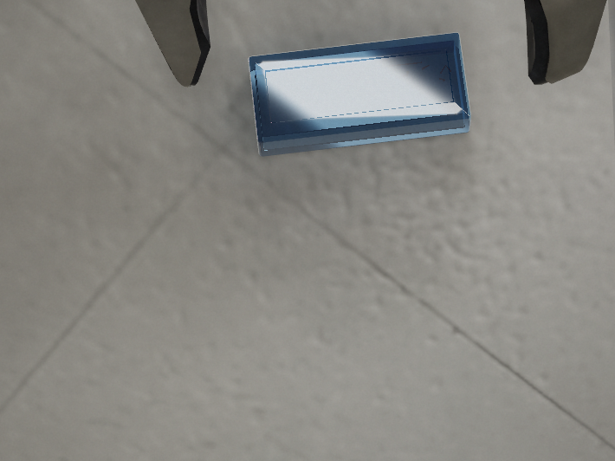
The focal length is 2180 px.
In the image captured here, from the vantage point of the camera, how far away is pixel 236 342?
48.8 centimetres

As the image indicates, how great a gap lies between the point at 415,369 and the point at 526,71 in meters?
0.07

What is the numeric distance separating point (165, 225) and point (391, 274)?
2.07 inches

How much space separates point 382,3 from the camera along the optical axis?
0.51 metres

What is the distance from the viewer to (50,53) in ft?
1.67

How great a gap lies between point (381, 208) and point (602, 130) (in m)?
0.05

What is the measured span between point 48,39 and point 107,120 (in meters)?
0.03

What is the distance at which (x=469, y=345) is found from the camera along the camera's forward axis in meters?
0.49

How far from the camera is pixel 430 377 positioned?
19.07 inches

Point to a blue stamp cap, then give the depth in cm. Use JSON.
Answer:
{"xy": [310, 85], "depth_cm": 49.4}

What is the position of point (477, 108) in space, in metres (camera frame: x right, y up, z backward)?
(0.039, 0.028, -0.502)

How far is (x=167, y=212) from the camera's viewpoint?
497 mm

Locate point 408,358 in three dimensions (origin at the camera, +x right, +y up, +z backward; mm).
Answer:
(23, -29, -486)

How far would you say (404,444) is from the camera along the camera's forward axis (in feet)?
1.58

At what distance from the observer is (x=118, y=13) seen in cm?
51.2
